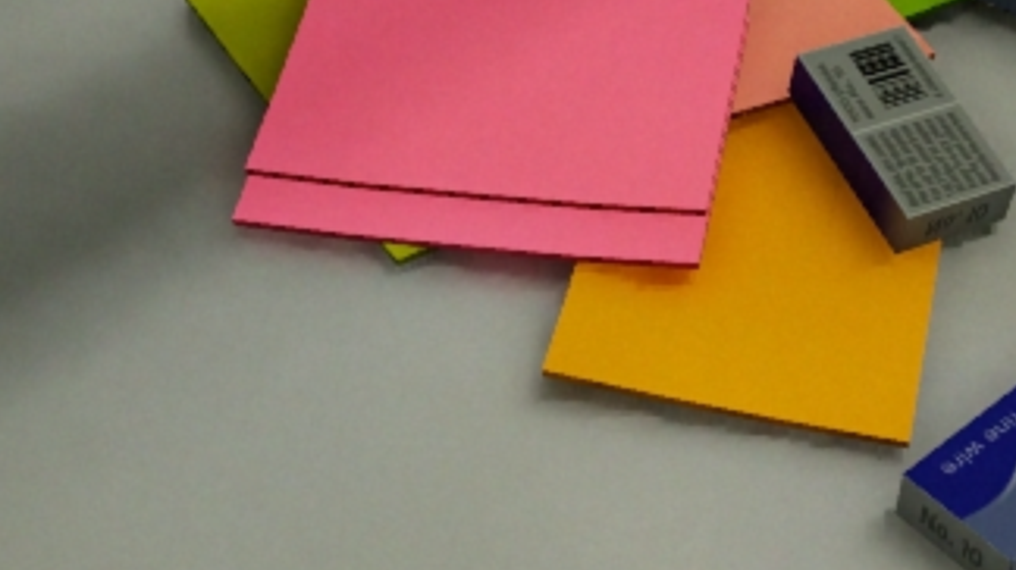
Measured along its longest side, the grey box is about 2.1 inches.
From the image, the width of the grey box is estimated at 1.3 inches.
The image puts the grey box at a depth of 18.0 inches.
